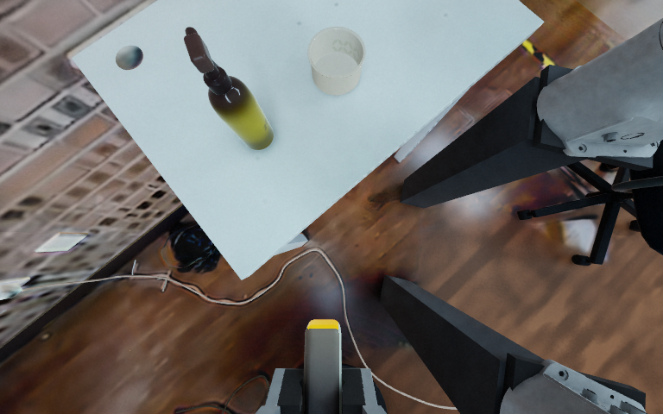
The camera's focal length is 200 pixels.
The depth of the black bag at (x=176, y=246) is 103.3 cm.
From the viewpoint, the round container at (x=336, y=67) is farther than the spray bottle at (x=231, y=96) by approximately 15.1 cm.
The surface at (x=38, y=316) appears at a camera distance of 99.7 cm.
